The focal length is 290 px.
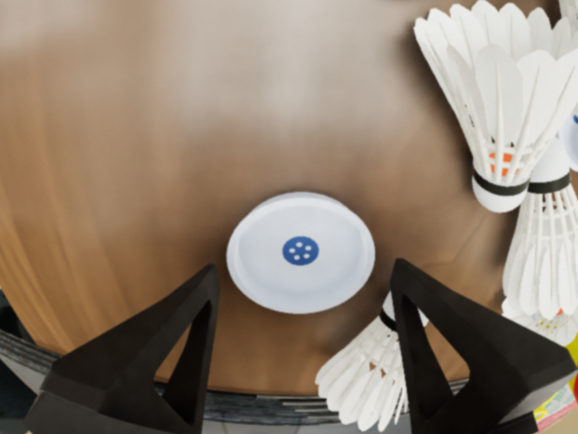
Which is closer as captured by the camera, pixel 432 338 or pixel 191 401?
pixel 191 401

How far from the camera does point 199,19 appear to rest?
0.077 m

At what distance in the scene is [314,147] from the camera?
0.330 ft

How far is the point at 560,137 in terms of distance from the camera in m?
0.082

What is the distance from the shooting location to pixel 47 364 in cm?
18.7

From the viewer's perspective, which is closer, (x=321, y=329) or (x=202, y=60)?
(x=202, y=60)

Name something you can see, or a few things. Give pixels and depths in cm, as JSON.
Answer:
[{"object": "shuttlecock", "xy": [347, 373], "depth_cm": 12.7}, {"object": "white tube cap", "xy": [328, 267], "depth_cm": 12.6}]

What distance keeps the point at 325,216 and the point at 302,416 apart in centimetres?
17.7

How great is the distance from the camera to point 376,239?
121 mm

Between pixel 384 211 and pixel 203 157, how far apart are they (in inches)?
2.92

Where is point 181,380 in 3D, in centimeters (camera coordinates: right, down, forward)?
(-3.8, 5.8, 8.7)

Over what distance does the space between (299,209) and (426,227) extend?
0.057 meters

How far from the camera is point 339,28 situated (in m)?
0.079

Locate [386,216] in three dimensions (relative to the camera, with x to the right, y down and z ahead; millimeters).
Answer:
(40, 0, 115)

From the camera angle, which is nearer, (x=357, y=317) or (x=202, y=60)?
(x=202, y=60)

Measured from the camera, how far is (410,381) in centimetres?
8.6

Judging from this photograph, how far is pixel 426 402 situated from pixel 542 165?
0.318 ft

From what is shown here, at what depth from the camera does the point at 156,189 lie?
4.28 inches
